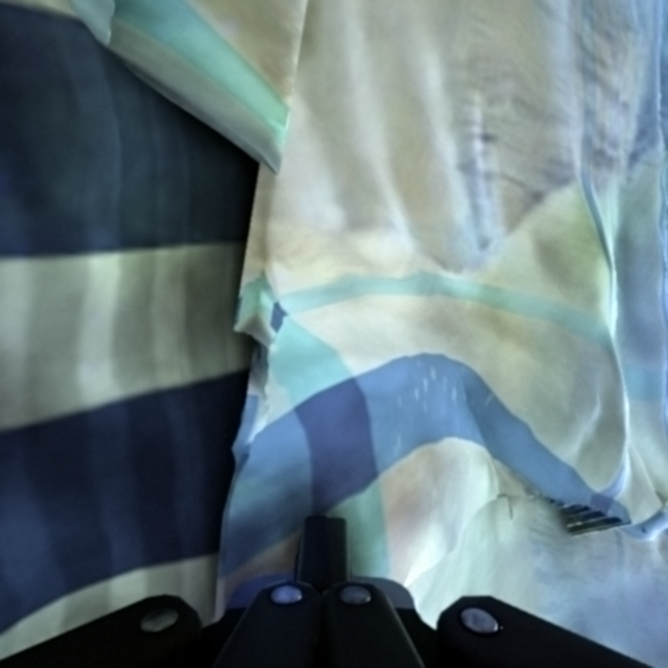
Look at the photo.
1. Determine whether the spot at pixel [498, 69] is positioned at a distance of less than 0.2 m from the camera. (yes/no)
yes
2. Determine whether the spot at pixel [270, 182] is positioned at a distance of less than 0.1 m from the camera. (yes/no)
yes
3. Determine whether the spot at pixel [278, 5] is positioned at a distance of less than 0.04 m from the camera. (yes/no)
no
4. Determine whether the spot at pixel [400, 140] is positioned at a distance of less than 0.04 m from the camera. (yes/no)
no
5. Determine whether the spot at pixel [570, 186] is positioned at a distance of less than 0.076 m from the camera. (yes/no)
no
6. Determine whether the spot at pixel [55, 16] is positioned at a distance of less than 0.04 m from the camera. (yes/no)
no
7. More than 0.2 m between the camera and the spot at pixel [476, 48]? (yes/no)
no
